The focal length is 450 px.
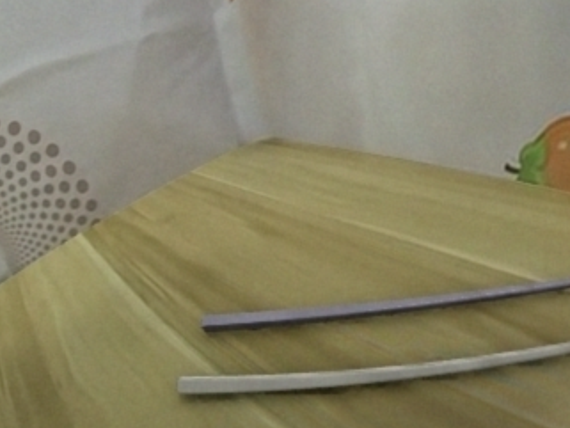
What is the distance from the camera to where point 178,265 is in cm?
32.4

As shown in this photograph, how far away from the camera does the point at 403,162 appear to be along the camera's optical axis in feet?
1.257

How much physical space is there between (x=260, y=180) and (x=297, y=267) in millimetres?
163

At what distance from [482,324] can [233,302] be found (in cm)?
14.4

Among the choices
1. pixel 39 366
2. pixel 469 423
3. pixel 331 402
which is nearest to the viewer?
pixel 469 423

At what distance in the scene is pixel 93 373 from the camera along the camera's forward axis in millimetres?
240

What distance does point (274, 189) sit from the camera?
0.400 metres

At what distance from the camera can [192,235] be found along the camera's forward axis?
0.362 metres

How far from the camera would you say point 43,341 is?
283 mm

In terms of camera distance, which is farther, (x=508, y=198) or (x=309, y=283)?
(x=508, y=198)

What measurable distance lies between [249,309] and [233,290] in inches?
1.02

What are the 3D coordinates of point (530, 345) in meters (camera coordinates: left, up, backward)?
(-0.108, -0.060, -0.173)

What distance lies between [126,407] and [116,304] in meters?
0.103

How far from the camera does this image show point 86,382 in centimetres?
23.5

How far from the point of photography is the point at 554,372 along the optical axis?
0.156 meters

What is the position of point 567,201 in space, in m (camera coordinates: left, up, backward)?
(-0.191, 0.010, -0.263)

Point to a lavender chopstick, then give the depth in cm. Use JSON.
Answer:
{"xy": [467, 297], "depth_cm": 20.6}

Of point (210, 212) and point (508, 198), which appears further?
point (210, 212)
